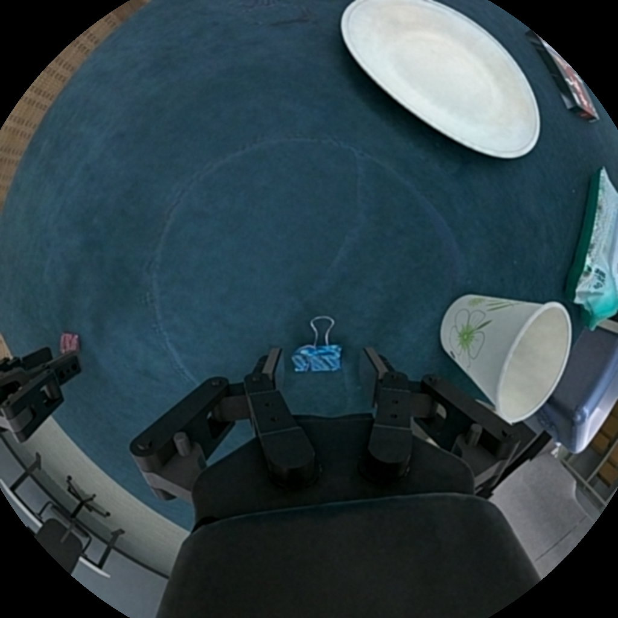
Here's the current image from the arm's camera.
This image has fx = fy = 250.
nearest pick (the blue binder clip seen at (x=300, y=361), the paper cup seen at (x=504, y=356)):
The paper cup
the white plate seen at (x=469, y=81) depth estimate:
11.5cm
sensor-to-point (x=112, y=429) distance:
19.1cm
